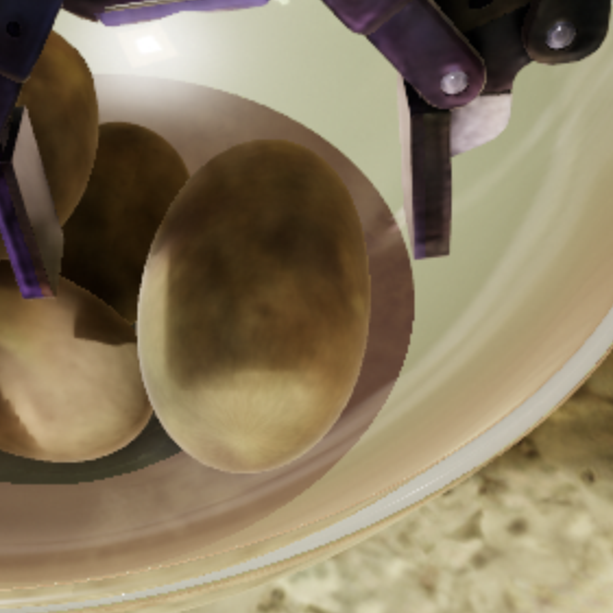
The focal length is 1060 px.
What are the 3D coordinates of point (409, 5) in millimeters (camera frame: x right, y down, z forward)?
(17, -51, 188)

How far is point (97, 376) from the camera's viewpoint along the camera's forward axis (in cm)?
25.3

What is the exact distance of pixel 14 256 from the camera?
8.79 inches

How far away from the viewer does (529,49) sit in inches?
7.72

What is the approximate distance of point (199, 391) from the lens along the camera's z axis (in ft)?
0.73

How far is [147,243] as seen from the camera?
0.971ft

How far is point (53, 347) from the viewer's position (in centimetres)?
25.1

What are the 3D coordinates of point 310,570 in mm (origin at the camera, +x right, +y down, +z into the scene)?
(1, 68, 273)

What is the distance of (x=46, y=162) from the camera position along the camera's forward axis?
0.825ft

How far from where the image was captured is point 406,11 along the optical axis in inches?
7.44

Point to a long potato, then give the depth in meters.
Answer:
(251,332), 0.221 meters
